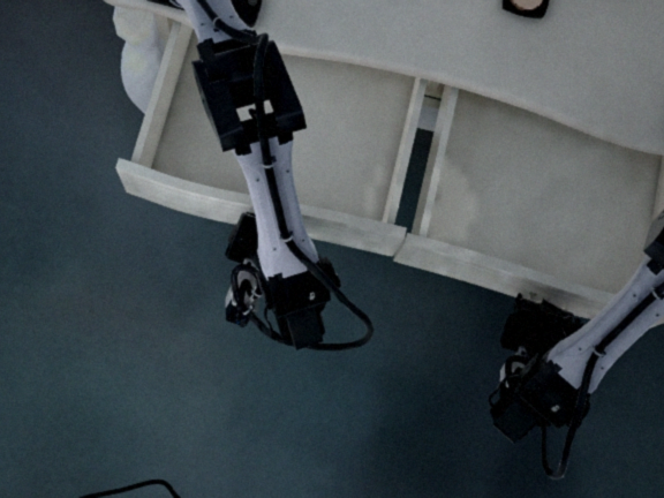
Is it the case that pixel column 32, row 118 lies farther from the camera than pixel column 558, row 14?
yes
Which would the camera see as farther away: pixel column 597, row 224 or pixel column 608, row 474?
pixel column 608, row 474
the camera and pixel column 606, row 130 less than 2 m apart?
yes
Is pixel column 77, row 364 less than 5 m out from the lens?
yes
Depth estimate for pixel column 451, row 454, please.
approx. 2.00 m
